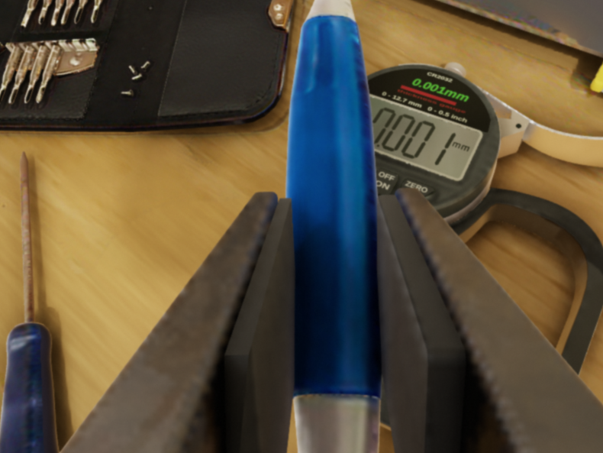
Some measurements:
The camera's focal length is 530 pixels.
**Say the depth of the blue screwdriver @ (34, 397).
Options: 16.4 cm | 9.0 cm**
16.4 cm

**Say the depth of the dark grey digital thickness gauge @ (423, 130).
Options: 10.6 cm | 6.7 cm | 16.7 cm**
16.7 cm

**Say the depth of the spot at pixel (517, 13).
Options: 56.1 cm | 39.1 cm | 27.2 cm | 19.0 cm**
19.0 cm

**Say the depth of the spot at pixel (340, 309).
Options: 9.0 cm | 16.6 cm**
9.0 cm

